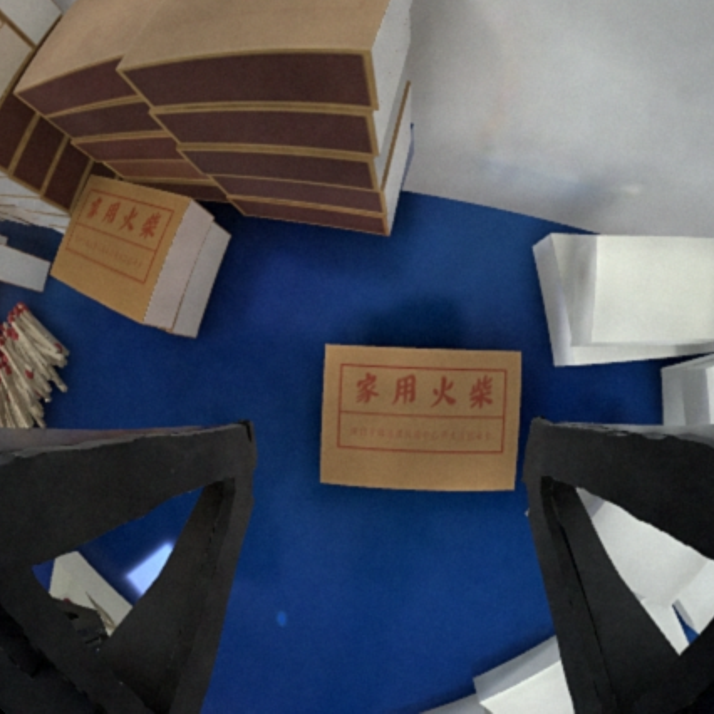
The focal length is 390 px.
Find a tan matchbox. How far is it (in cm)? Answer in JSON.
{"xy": [421, 441], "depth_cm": 9.1}
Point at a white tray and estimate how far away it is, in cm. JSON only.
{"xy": [676, 269], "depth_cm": 8.3}
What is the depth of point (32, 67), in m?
0.053
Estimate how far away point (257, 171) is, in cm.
8.5
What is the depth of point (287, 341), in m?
0.112
